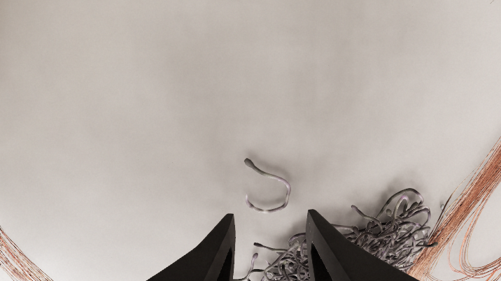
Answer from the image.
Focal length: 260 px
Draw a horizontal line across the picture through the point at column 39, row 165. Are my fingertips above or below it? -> below
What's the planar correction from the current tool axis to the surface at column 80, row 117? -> left 9.1 centimetres / up 4.5 centimetres
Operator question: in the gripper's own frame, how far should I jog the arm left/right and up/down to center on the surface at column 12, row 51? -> left 13.9 centimetres / up 8.2 centimetres
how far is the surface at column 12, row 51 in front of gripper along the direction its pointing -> approximately 1.3 centimetres
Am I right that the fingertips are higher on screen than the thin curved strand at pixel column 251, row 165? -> no
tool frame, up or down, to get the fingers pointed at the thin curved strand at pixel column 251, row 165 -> up
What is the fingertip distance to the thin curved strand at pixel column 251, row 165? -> approximately 2.8 centimetres
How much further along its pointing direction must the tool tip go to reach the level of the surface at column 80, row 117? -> approximately 1.3 centimetres
